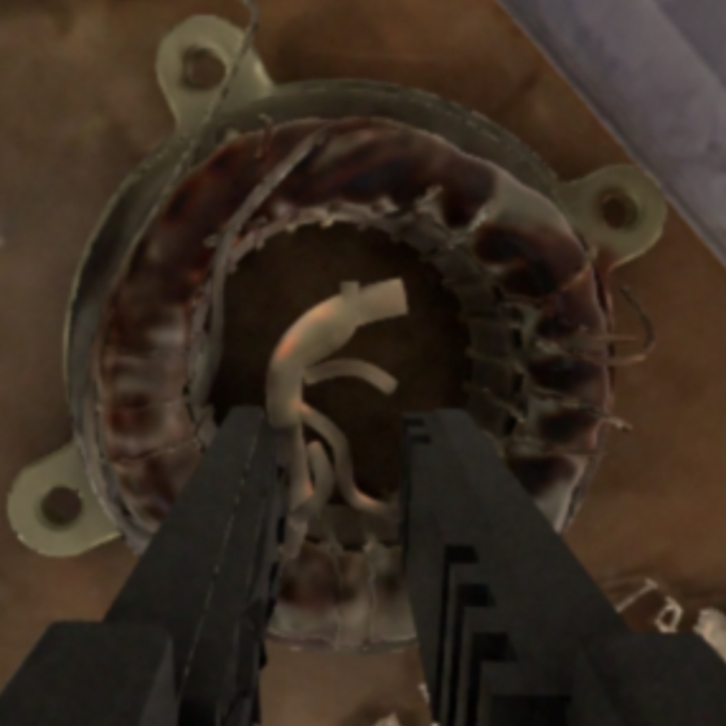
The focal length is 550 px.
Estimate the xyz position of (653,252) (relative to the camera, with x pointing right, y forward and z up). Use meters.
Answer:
(0.069, 0.137, 0.028)

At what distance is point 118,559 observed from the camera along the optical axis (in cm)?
12.5

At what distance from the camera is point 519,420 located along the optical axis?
0.095 meters

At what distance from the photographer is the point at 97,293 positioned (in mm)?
83

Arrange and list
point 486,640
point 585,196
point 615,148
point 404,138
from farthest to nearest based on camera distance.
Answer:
point 615,148 → point 585,196 → point 404,138 → point 486,640

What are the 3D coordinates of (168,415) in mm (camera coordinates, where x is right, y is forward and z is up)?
(-28, 78, -7)

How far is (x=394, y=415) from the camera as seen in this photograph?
0.431ft

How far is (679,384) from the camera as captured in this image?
14.2cm

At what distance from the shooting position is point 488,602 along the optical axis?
38 millimetres

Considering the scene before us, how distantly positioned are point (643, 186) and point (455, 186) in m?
0.054

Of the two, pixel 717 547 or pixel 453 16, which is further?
pixel 717 547

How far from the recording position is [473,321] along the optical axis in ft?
0.354

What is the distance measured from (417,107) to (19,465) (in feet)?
0.363

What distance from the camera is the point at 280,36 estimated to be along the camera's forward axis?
0.117m

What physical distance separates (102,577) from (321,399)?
6.3 centimetres

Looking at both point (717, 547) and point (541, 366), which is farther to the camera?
point (717, 547)

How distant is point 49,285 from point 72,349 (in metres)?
0.042
